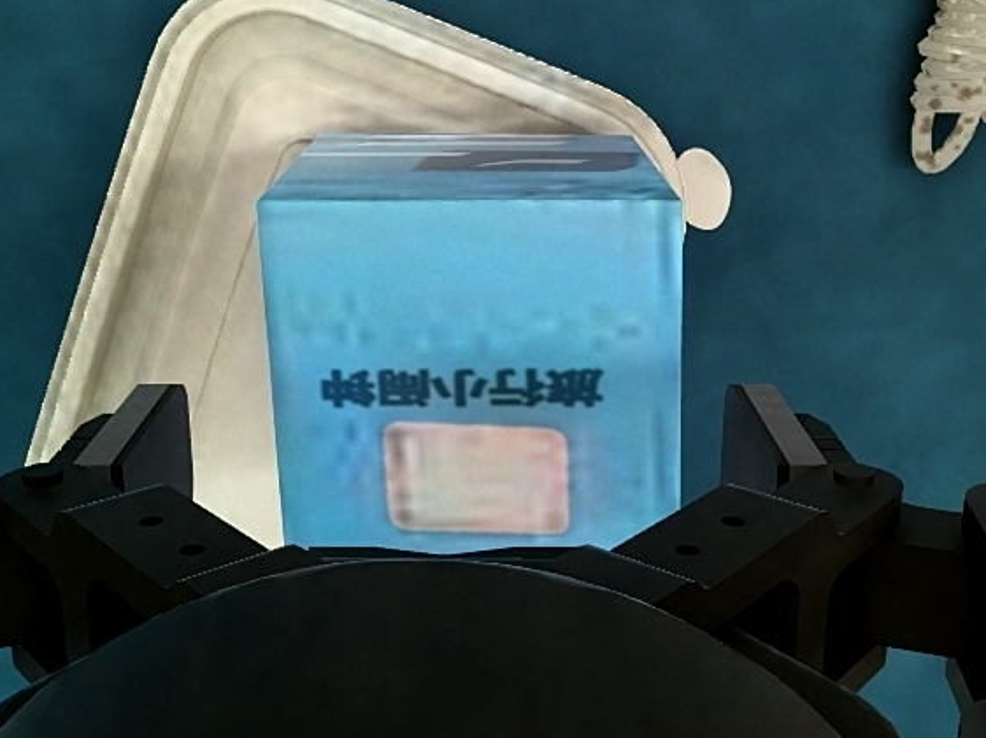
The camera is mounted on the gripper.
Q: How far away from the viewer does point [262, 423] sit?
A: 12.3 in.
Q: whats the distance gripper tips -> point [337, 246]
A: 1.4 in.
Q: Work out where to send the fingers, relative to themselves, to reach point [500, 325].
A: 0.3 in to the right, 0.6 in up and 0.5 in forward.
Q: Is the gripper more to the left than point [262, 423] is?
A: No.
